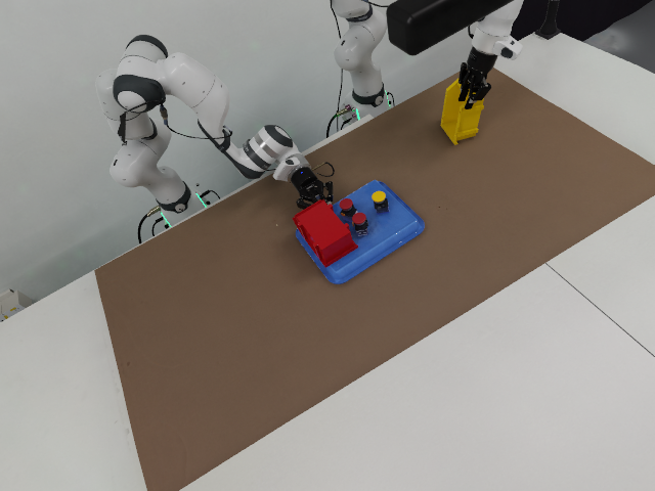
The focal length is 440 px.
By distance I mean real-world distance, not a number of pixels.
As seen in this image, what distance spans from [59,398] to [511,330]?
1.218 metres

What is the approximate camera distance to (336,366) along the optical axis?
1109 mm

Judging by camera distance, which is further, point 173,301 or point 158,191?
point 158,191

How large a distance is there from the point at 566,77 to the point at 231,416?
5.012 feet

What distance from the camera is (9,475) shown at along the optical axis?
1132 mm

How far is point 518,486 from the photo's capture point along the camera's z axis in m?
0.884

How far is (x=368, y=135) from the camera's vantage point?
1.567m

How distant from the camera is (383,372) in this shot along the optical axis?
107.2cm

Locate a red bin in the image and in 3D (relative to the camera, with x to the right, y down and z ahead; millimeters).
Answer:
(314, 224), at (-36, -59, 1237)

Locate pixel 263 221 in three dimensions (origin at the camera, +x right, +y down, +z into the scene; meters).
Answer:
(-0.209, -0.079, 1.441)

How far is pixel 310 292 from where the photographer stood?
125.0cm

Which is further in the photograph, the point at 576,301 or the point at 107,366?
the point at 107,366

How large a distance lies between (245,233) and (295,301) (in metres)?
0.321

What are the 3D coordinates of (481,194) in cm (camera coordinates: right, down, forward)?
(45.9, -15.1, 131.8)

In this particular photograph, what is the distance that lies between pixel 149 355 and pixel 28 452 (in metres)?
0.377

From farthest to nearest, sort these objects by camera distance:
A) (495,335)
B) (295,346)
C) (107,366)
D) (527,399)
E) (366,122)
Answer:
(366,122)
(107,366)
(295,346)
(495,335)
(527,399)

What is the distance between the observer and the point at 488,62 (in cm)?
120.0

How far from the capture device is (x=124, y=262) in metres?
1.461
